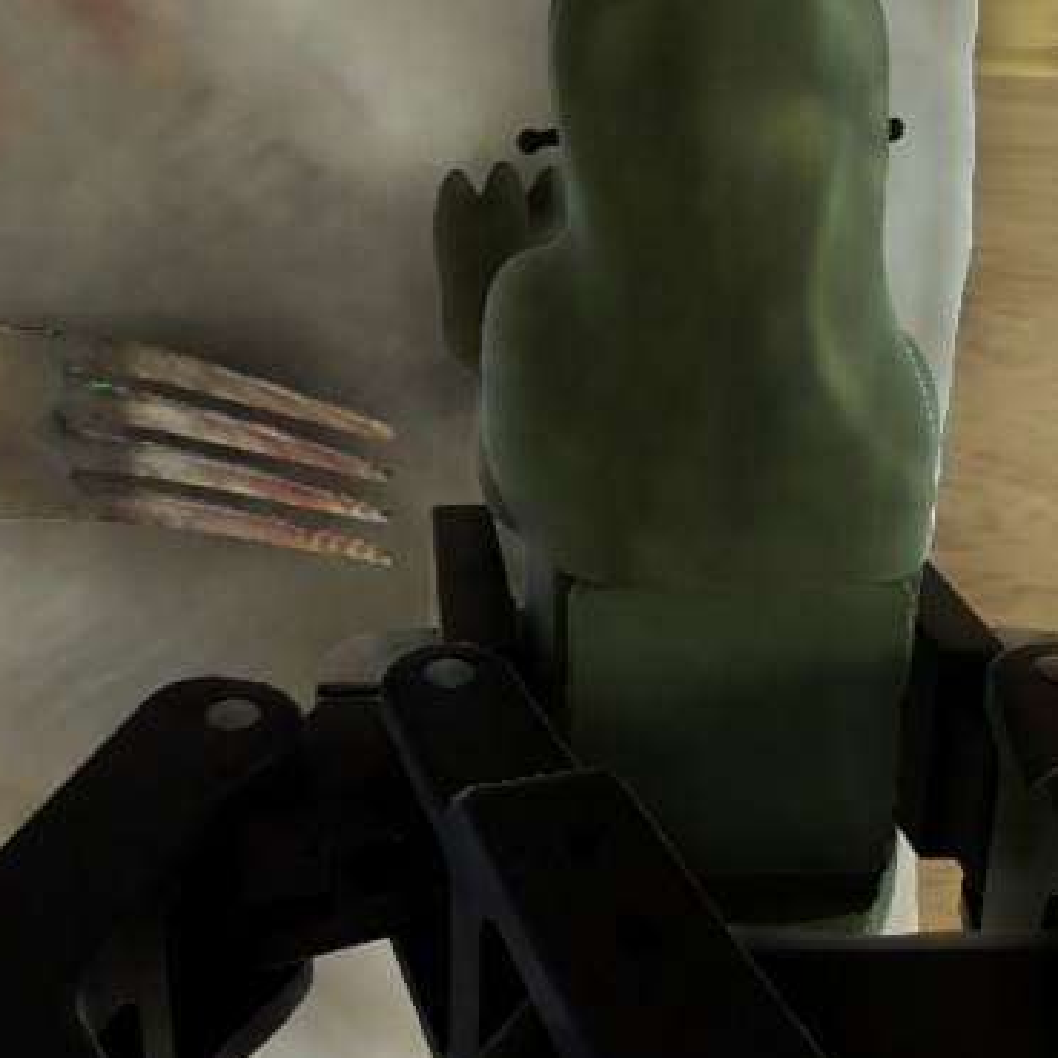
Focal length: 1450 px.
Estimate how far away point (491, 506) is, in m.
0.159
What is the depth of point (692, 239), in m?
0.120
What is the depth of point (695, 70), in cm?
12.0
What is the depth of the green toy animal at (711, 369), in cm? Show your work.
Actual span ≈ 4.0 cm
Endpoints: (476, 399), (916, 344)
Span in the image = √((916 - 476)² + (399 - 344)²) = 443 px
Depth = focal length · actual span / span in the image = 1450 · 4.0 / 443 = 13.1 cm
